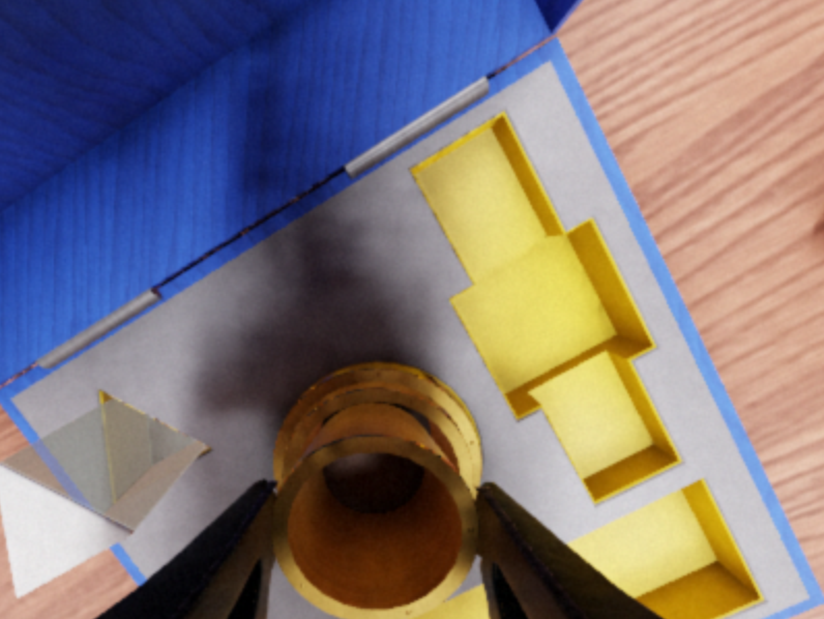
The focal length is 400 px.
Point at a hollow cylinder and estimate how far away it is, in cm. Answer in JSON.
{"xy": [367, 549], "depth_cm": 9.8}
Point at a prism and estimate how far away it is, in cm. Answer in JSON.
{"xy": [65, 520], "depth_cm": 8.1}
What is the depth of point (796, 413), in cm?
13.6
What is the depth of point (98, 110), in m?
0.09
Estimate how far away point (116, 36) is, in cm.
7.4
